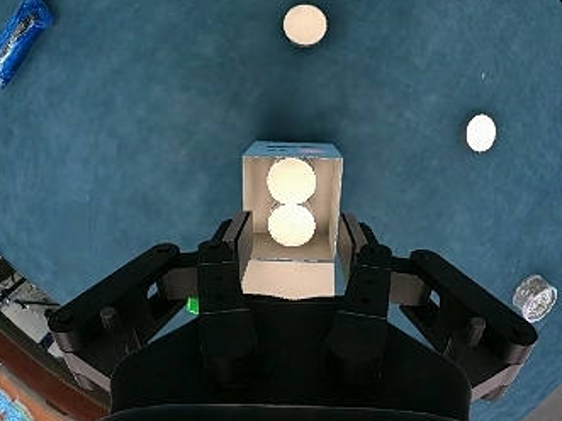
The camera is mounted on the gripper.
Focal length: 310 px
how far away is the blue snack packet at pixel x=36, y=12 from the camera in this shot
9.0 in
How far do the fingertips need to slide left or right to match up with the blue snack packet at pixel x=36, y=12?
left: 11.6 in
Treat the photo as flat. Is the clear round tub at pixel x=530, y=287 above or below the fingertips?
below
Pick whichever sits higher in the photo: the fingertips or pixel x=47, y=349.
the fingertips
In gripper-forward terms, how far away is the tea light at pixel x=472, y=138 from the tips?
5.2 in
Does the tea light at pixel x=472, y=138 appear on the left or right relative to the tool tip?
right
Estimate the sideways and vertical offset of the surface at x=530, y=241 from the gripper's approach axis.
right: 12.1 in, down: 3.7 in
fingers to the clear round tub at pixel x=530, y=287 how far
14.9 in
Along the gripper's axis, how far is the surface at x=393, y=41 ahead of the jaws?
5.8 in
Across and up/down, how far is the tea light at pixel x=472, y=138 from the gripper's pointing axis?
right: 6.9 in, up: 1.4 in
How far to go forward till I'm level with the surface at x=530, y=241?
5.8 in
